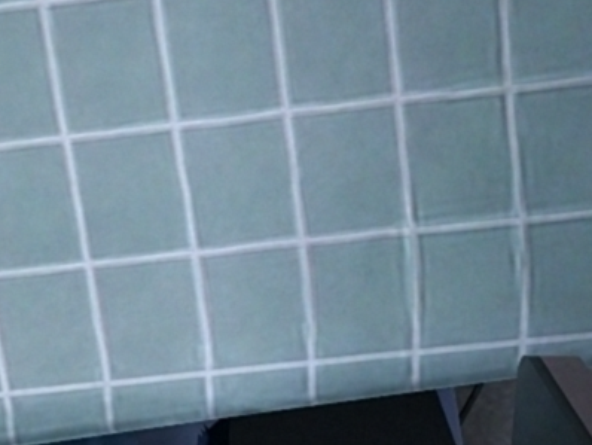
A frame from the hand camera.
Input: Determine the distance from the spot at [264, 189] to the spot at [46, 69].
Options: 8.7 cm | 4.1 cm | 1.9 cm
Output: 8.7 cm
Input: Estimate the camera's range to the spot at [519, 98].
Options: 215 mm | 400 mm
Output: 400 mm
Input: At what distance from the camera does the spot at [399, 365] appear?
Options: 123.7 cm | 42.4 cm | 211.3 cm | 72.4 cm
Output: 42.4 cm
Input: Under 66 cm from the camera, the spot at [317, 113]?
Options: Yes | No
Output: Yes
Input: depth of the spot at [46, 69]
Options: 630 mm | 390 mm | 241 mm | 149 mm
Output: 390 mm
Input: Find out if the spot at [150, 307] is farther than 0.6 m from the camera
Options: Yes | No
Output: No
